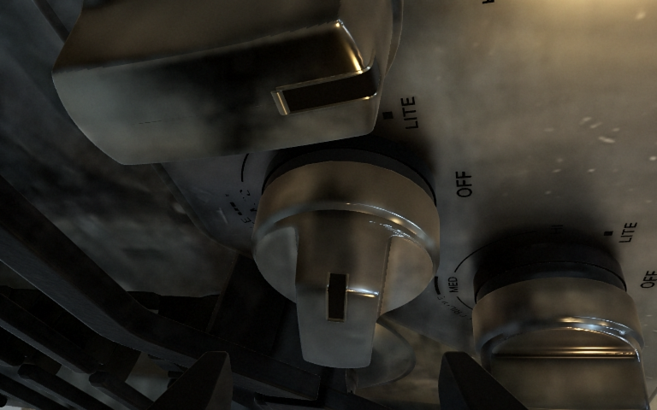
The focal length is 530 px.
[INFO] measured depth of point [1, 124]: 189 mm
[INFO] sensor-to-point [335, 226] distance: 101 mm
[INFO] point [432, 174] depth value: 123 mm
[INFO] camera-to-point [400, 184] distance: 109 mm
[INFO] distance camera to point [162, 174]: 134 mm
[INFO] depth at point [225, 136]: 62 mm
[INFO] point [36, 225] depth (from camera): 116 mm
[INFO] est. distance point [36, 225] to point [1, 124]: 95 mm
